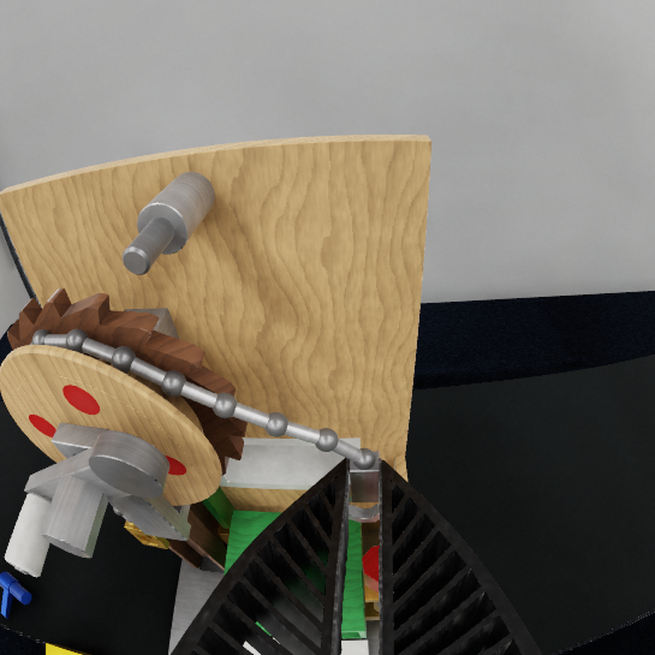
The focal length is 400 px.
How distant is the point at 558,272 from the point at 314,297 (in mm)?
600

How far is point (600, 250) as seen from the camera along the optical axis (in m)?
0.56

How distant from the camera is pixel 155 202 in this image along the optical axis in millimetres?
97

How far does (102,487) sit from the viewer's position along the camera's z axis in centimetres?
10.0

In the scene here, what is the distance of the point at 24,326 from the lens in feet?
0.34

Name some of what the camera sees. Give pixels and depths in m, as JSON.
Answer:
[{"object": "chain", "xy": [369, 460], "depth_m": 0.120}, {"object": "crank", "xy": [52, 513], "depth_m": 0.089}]

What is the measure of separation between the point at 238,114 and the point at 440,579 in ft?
1.71

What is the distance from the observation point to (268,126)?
464mm

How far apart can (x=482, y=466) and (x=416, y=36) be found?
48.9cm

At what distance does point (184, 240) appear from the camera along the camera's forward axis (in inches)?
4.08

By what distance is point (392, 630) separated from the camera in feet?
0.22

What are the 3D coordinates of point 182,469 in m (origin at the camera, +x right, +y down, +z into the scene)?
(-0.048, 0.046, 0.120)

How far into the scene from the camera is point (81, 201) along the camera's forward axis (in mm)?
123

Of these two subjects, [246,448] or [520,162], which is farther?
[520,162]

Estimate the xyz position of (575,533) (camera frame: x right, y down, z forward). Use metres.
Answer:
(0.211, 0.188, 0.270)

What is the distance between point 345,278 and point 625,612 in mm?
352

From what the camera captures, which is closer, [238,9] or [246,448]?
[246,448]

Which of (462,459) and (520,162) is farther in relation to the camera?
(520,162)
